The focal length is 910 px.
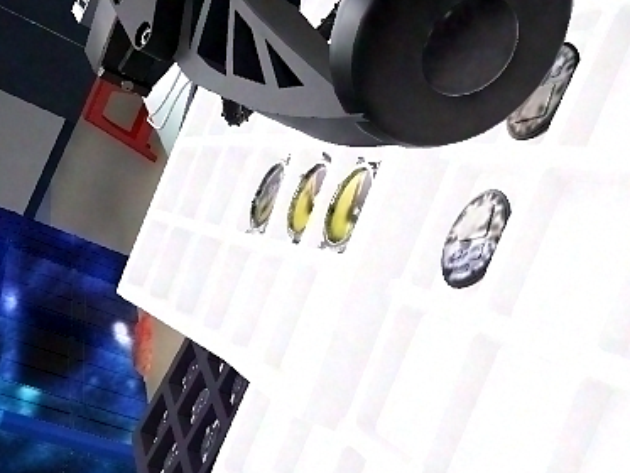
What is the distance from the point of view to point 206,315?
67.1cm

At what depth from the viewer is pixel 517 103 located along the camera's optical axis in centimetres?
18.0

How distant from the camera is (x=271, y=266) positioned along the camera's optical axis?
2.000ft

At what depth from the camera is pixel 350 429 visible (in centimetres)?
44.8

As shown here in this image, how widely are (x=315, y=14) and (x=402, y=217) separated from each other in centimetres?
26.6

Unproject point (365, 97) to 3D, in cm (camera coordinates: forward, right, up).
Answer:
(16.6, 0.9, 2.5)

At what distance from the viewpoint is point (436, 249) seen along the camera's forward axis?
45.5 cm

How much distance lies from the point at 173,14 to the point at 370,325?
0.908 ft

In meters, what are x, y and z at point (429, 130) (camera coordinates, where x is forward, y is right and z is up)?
(0.176, 0.022, 0.020)

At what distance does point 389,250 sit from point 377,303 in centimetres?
2.8

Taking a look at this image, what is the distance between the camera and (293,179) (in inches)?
24.06

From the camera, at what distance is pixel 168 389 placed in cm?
113.8

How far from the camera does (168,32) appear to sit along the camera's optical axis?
0.211 m

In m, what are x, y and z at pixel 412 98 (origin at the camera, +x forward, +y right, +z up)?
(0.169, 0.018, 0.025)

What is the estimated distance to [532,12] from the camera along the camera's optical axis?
0.546 ft
